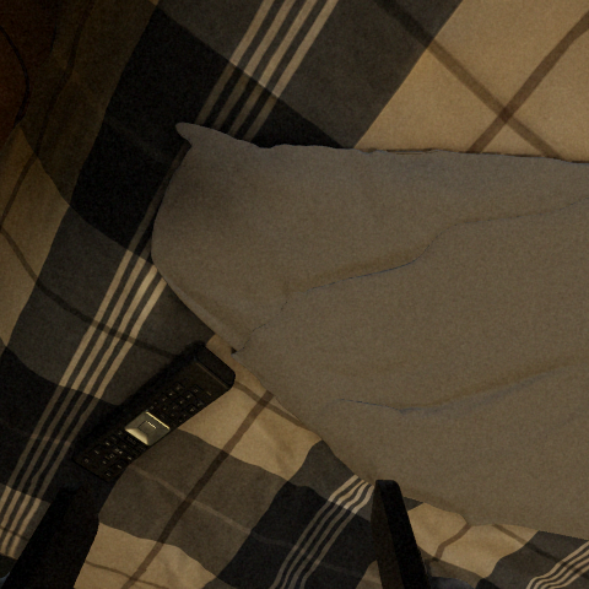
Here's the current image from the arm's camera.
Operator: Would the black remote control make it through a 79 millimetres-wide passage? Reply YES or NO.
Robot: YES
